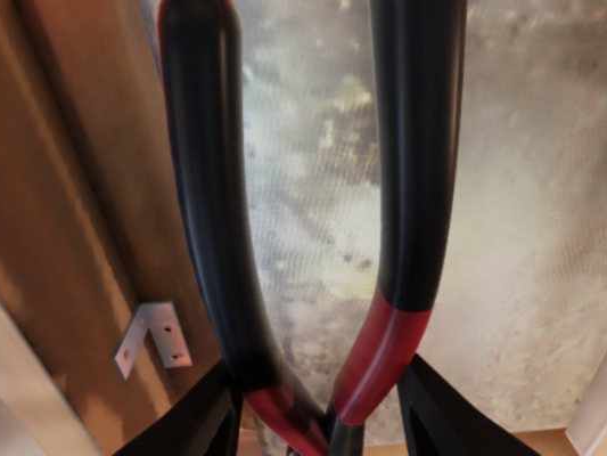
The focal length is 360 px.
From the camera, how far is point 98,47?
10.3 cm

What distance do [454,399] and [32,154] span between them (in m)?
0.119

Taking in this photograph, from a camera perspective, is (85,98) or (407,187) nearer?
(407,187)

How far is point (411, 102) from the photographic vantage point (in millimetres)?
56

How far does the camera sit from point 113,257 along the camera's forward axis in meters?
0.134

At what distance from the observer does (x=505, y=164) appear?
3.94 inches

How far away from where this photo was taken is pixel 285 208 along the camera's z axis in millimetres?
105

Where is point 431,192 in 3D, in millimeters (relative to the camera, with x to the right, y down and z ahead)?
(23, -6, 64)

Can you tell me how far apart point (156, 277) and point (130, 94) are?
6.9cm

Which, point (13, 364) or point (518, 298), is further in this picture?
point (518, 298)

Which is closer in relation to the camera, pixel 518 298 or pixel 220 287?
pixel 220 287

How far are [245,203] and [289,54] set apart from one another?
0.129 feet

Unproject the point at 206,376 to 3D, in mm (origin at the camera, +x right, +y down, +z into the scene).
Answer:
(-23, 35, 87)

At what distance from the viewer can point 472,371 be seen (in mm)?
146

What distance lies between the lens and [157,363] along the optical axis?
6.42 inches

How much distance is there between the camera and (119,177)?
12.3 cm

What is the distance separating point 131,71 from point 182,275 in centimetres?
7.4
